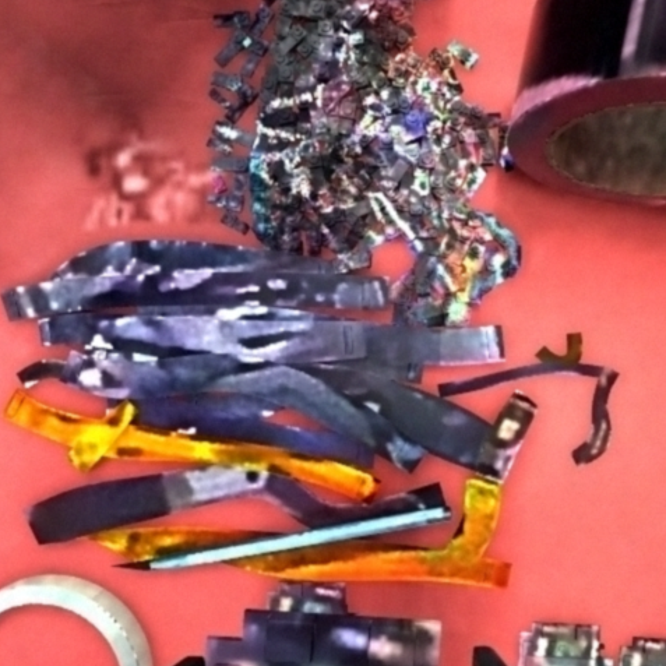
| measured depth of the orange strip located at (x=356, y=561) | 24.5 cm |
| measured depth of the dark strip located at (x=111, y=298) | 26.5 cm |
| measured depth of the point at (x=137, y=98) | 27.2 cm |
| measured depth of the point at (x=180, y=550) | 26.0 cm |
| measured depth of the point at (x=514, y=119) | 17.9 cm |
| measured depth of the point at (x=633, y=434) | 22.6 cm |
| farther of the point at (x=589, y=310) and the point at (x=64, y=503) | The point at (x=64, y=503) |
| the point at (x=514, y=119) to the orange strip located at (x=356, y=561) dist | 21.2 cm |
